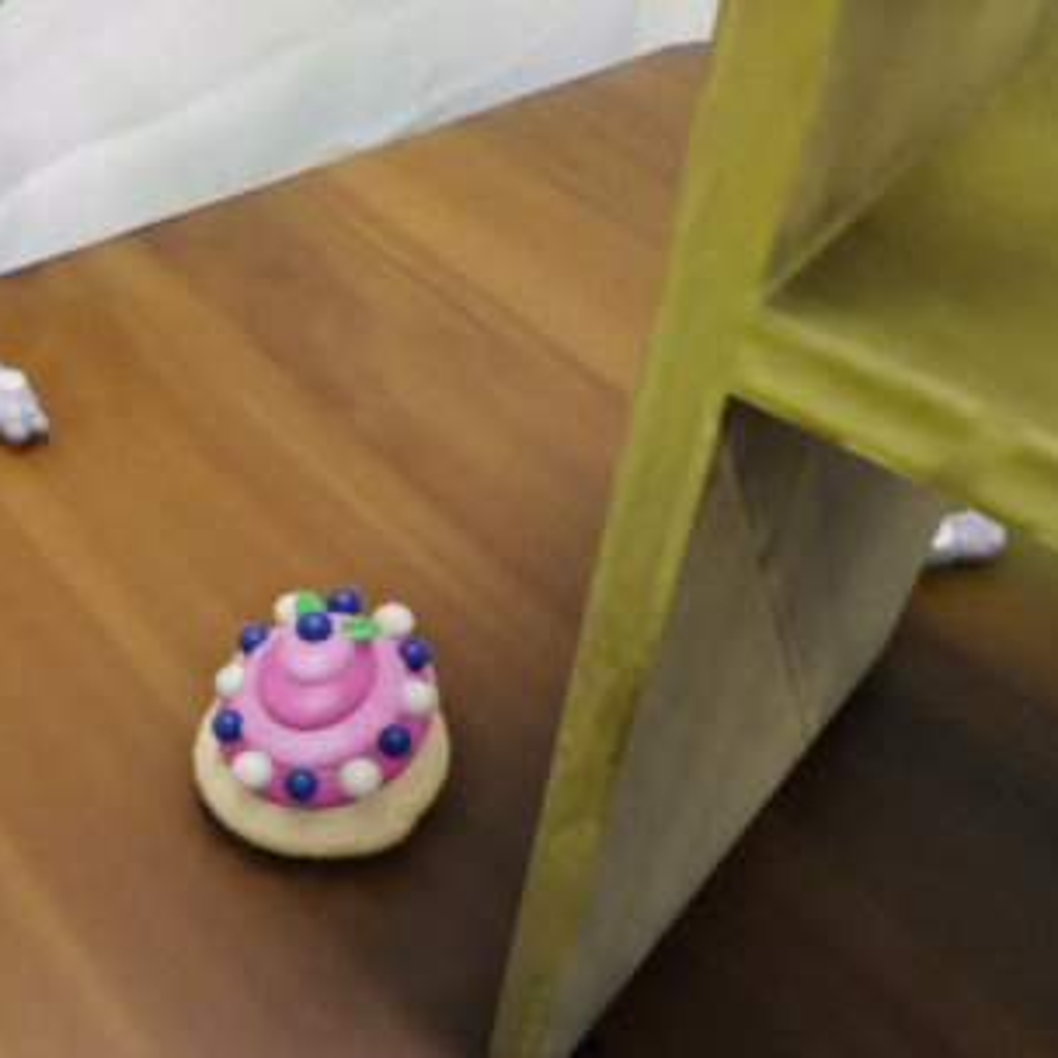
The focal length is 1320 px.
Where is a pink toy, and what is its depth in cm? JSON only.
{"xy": [356, 694], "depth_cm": 25.3}
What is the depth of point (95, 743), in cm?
28.1
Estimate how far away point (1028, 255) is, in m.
0.116
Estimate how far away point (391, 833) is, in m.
0.257
